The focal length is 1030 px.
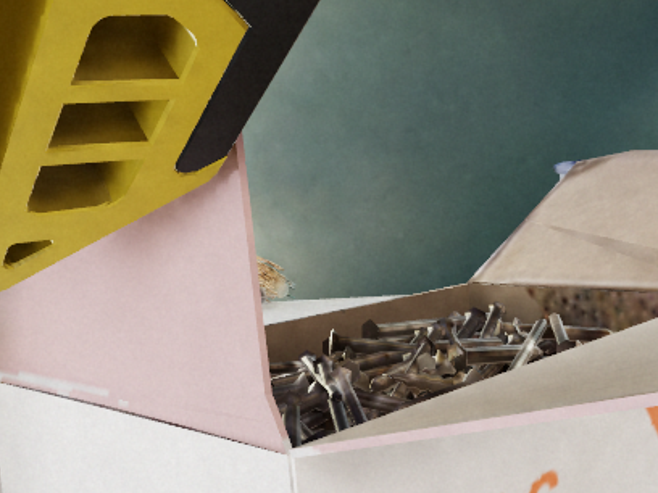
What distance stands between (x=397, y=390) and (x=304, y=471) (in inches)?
2.17

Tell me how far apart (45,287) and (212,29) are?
0.271ft

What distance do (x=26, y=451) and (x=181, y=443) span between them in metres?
0.05

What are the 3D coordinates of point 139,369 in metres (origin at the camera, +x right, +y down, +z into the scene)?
(-0.027, 0.018, 0.147)

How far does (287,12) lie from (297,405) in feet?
0.27

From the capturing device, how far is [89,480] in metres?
0.16

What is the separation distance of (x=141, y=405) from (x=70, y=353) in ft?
0.07

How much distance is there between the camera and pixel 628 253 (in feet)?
0.77

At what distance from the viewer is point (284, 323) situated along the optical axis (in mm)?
225

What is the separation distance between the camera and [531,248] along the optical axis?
0.26 meters

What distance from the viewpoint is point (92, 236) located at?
12.4 centimetres

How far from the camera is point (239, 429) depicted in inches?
5.15

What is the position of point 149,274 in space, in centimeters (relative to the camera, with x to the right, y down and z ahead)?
(-2.5, 0.4, 14.6)

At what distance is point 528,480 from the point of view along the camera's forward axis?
0.16m

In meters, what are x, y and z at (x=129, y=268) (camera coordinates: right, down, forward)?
(-0.029, 0.003, 0.149)

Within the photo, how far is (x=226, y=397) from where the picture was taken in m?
0.13

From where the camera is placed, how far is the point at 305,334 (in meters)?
0.23

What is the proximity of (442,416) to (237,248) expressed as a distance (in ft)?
0.11
